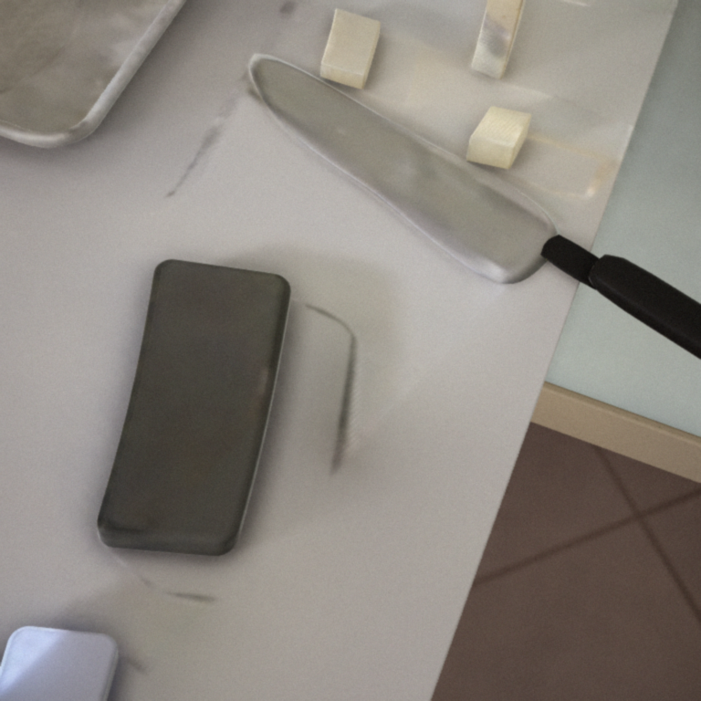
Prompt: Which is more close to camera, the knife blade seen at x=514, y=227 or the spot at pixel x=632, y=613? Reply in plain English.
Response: Of the two, the knife blade seen at x=514, y=227 and the spot at pixel x=632, y=613, the one nearest the camera is the knife blade seen at x=514, y=227.

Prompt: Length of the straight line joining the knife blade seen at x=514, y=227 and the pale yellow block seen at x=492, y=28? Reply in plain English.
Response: The segment joining the knife blade seen at x=514, y=227 and the pale yellow block seen at x=492, y=28 has a length of 4.7 inches.

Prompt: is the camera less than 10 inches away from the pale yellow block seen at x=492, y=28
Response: No.

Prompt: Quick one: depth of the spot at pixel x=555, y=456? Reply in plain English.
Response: From the viewpoint of this photo, the spot at pixel x=555, y=456 is 63.0 inches away.

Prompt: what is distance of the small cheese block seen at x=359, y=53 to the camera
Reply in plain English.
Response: The small cheese block seen at x=359, y=53 sits 33.4 inches from the camera.

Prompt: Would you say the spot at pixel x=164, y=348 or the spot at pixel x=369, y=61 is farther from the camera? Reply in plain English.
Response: For the spot at pixel x=164, y=348 versus the spot at pixel x=369, y=61, the deeper object is the spot at pixel x=369, y=61.

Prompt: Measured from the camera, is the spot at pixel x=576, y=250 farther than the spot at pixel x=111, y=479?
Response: Yes.

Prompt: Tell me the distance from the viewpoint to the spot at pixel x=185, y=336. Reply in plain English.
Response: The range from the camera to the spot at pixel x=185, y=336 is 28.7 inches.

